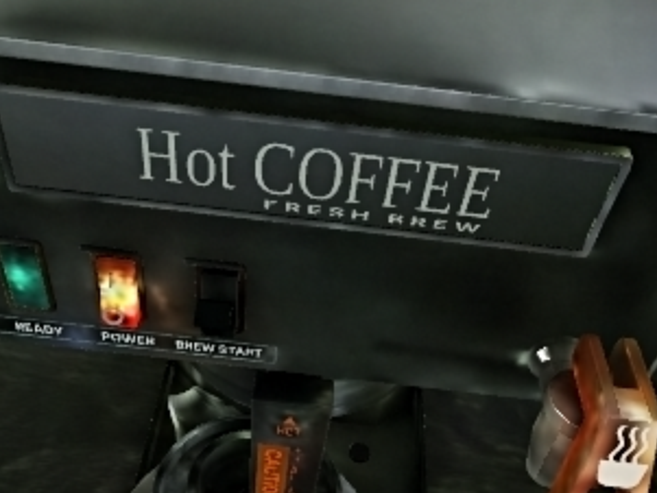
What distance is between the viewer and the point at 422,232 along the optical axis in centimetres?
18.8

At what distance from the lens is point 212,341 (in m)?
0.227

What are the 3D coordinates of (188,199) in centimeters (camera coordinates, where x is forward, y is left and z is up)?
(18.5, 3.6, 1.1)

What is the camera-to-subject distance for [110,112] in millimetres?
169

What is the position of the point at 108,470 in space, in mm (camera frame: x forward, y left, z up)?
(564, 174, -177)

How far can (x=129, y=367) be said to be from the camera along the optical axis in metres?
0.642

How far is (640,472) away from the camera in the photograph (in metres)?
0.177

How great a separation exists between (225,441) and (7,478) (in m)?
0.267

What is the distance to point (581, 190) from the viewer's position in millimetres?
178

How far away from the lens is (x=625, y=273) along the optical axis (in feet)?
0.654

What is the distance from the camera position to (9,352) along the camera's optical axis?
0.640 m

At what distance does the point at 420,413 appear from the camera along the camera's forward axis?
1.961ft

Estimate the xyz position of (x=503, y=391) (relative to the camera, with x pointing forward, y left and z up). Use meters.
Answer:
(0.236, -0.056, -0.047)
